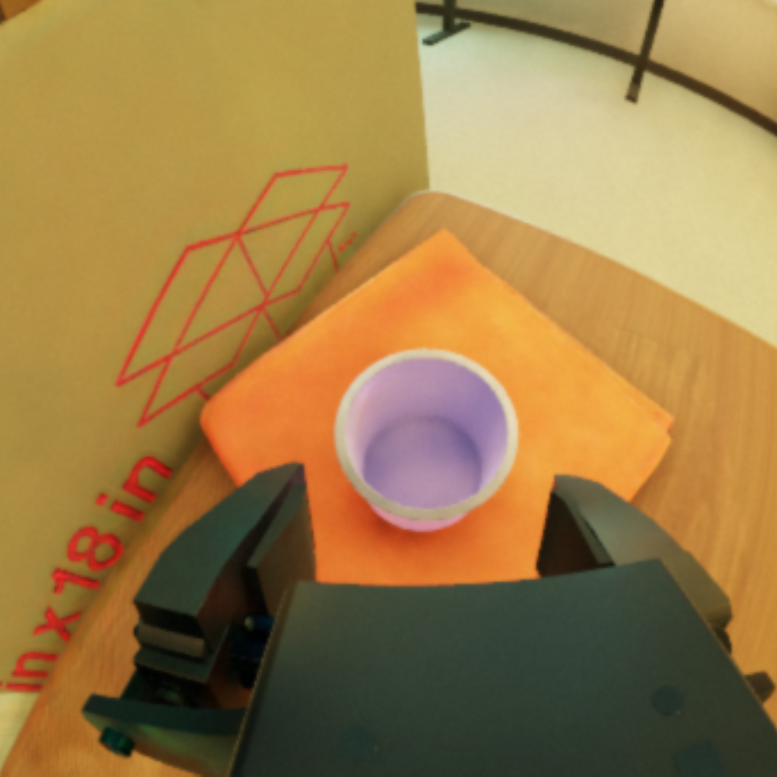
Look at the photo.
Prompt: Could a parallel gripper set to 1 inch close around the cup?
Response: no

